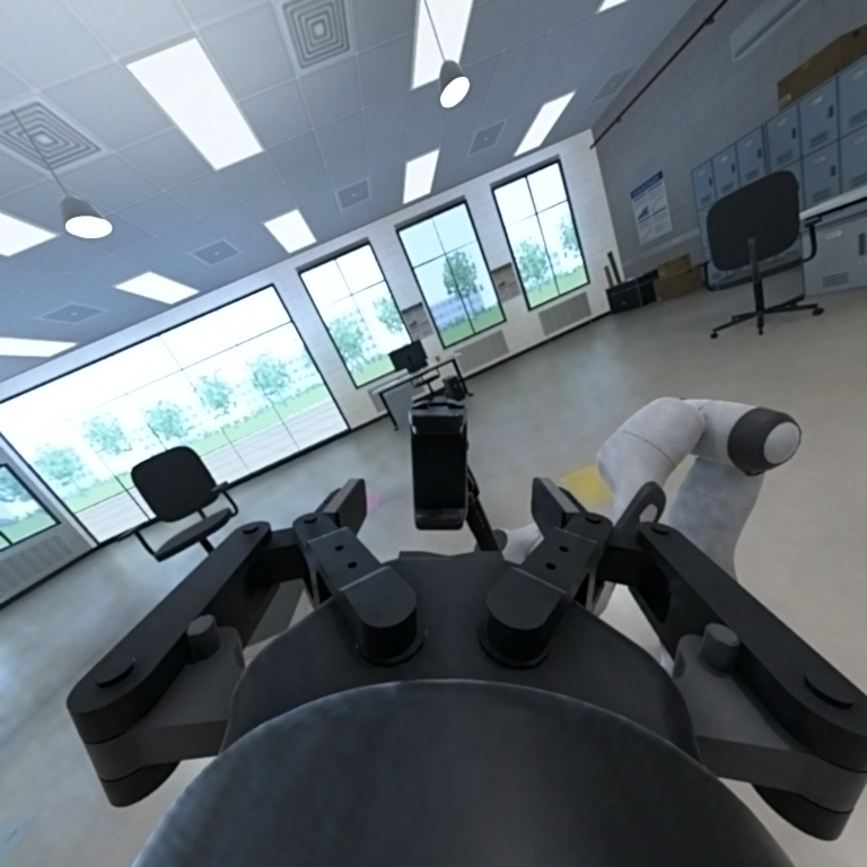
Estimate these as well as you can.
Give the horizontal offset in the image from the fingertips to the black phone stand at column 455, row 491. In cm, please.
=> right: 0.6 centimetres
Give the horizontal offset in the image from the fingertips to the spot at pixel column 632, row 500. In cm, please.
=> right: 29.3 centimetres
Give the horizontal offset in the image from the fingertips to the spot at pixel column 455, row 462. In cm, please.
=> right: 0.6 centimetres
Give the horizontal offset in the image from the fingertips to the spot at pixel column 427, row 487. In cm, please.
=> left: 1.4 centimetres
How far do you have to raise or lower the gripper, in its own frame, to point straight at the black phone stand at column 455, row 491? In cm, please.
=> down: 2.1 centimetres
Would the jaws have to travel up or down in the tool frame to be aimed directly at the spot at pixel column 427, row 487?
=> down
